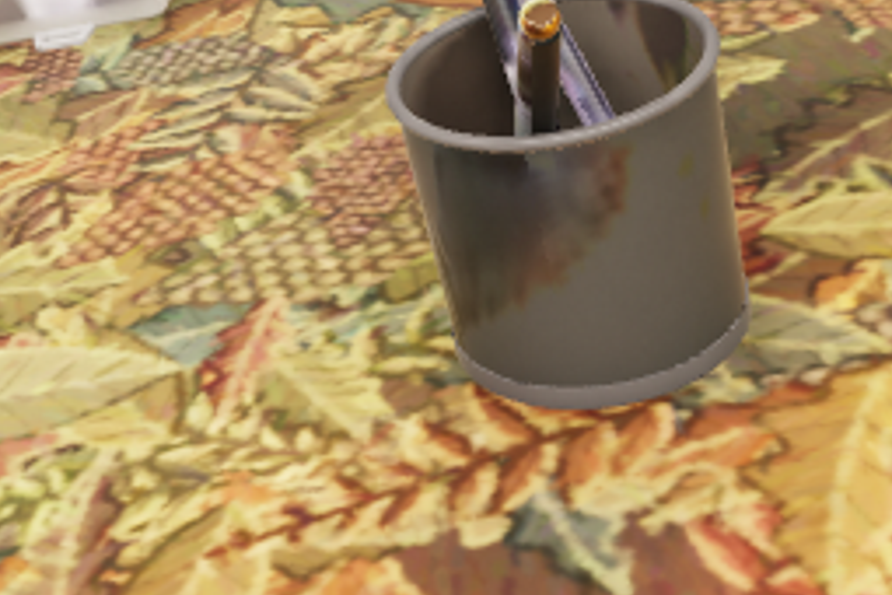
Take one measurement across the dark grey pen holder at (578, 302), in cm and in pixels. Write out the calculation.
Real size ≈ 7.6 cm
Opposite edges: (430, 237), (726, 163)
Size in the image = √((726 - 430)² + (237 - 163)²) = 305 px
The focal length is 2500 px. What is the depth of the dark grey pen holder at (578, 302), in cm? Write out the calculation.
Distance from the camera = focal length × real size / size in the image = 2500 × 7.6 / 305 = 62.3 cm
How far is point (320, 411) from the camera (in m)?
0.66
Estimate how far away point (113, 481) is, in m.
0.66
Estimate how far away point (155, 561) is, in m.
0.62
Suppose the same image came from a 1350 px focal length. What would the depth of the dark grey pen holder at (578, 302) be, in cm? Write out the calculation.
Distance from the camera = focal length × real size / size in the image = 1350 × 7.6 / 305 = 33.6 cm
